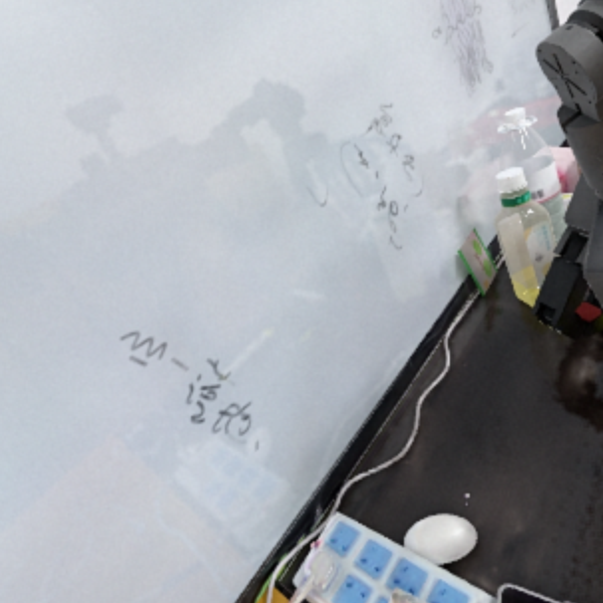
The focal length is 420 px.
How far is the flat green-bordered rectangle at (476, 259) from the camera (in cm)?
86.4
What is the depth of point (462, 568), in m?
0.444
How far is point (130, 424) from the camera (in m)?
0.408
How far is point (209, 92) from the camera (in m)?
0.469
